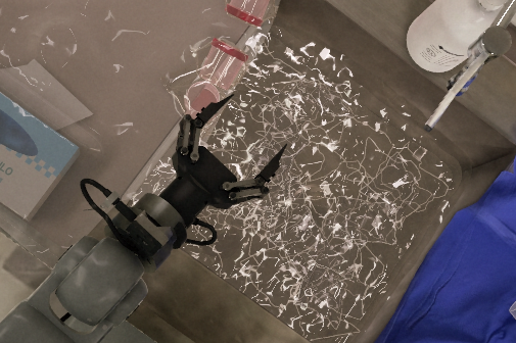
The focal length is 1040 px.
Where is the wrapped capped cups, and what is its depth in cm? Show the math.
Position in the image: (228, 81)
Edge pixels: (220, 81), (246, 73)
Size in the image = √((246 − 220)² + (81 − 73)²) = 27 px
Physical size ≈ 3.7 cm
Distance = focal length × physical size / size in the image = 1040 × 3.7 / 27 = 142.5 cm
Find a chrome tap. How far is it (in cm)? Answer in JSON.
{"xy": [495, 46], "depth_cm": 112.6}
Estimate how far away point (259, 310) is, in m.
1.356
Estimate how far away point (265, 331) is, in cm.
135.4
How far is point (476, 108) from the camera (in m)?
1.449
